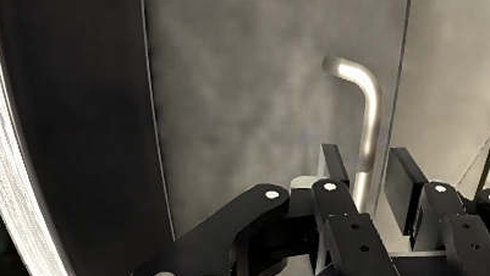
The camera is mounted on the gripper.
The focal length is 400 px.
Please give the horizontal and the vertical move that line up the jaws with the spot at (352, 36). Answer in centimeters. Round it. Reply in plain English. That's 0 centimetres to the left and 5 centimetres up.
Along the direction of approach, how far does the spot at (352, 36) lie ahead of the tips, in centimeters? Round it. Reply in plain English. About 3 centimetres.
